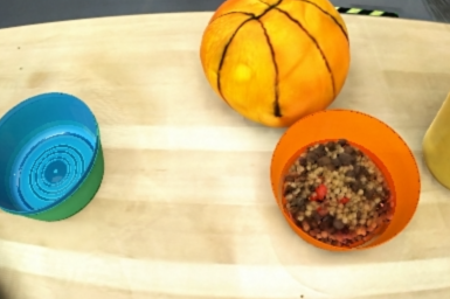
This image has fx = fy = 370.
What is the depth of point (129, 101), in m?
0.378
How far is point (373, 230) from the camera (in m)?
0.267
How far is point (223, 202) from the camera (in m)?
0.309
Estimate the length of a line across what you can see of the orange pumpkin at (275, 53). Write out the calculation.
Real span ≈ 12.8 cm
Edge pixels: (211, 86), (343, 20)
Span in pixels = √((343 − 211)² + (86 − 20)²) = 148 px
